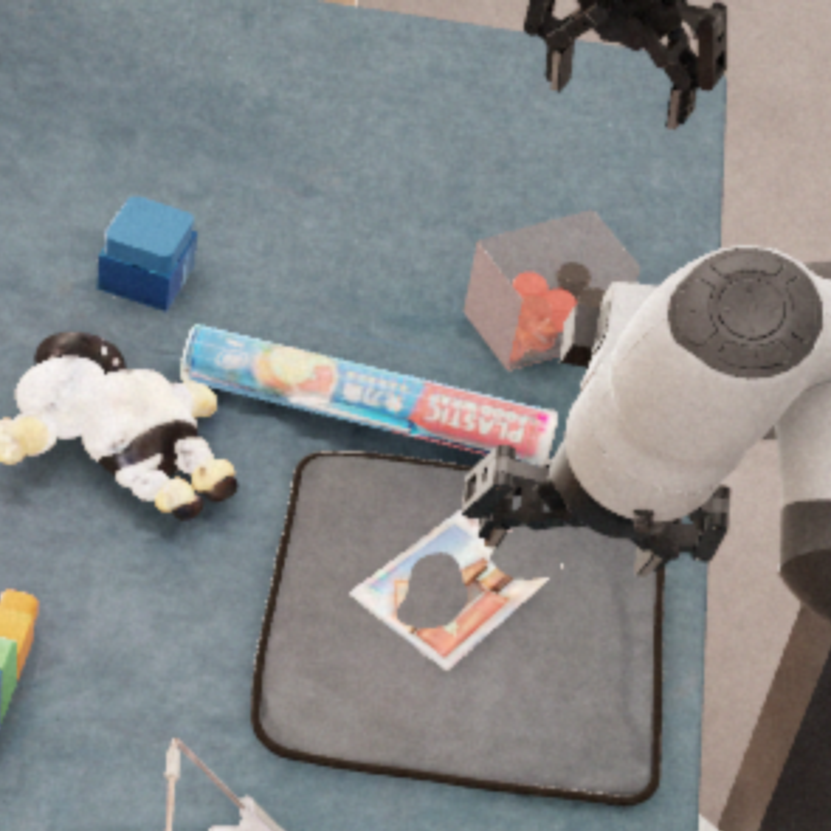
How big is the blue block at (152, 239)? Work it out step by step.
Real size ~ 8.2 cm
Edges: (132, 301), (164, 205)
Size in pixels = sqrt((164 - 132)**2 + (301 - 205)**2) = 101 px
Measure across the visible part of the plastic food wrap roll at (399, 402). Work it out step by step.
Real size ~ 29.3 cm
Edges: (183, 350), (551, 440)
Size in pixels = sqrt((551 - 183)**2 + (440 - 350)**2) = 379 px
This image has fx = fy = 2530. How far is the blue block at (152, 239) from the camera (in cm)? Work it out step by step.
Depth = focal length * real size / size in pixels = 2530 * 8.2 / 101 = 205.4 cm
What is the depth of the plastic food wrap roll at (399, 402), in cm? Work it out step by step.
Depth = focal length * real size / size in pixels = 2530 * 29.3 / 379 = 195.6 cm
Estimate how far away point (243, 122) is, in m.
2.234
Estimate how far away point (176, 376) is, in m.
2.015
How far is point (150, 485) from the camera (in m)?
1.876
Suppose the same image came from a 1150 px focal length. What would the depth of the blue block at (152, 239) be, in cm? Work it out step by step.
Depth = focal length * real size / size in pixels = 1150 * 8.2 / 101 = 93.4 cm
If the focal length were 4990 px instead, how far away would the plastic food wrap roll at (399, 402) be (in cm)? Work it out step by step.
Depth = focal length * real size / size in pixels = 4990 * 29.3 / 379 = 385.8 cm
